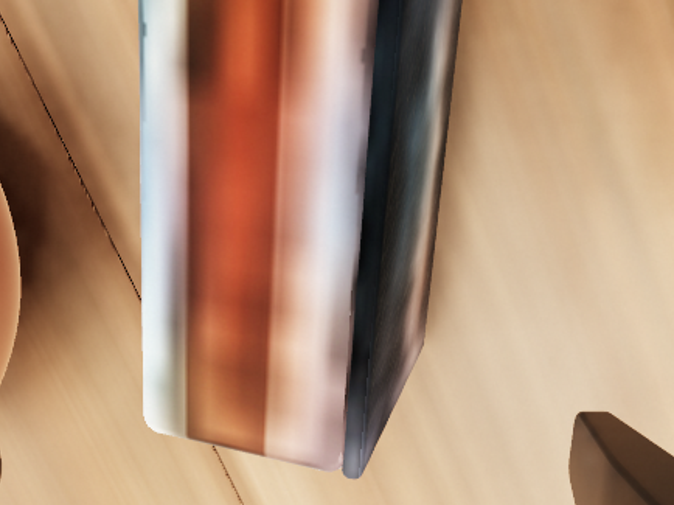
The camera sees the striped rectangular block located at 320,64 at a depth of 11.8 cm.
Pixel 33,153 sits 20.0 cm from the camera.
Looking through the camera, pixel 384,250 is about 12.7 cm away.
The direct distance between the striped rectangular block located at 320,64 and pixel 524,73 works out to 5.9 cm.
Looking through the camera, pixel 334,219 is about 12.5 cm away.
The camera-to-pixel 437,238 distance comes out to 17.8 cm.
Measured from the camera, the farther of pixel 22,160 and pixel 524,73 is pixel 22,160.
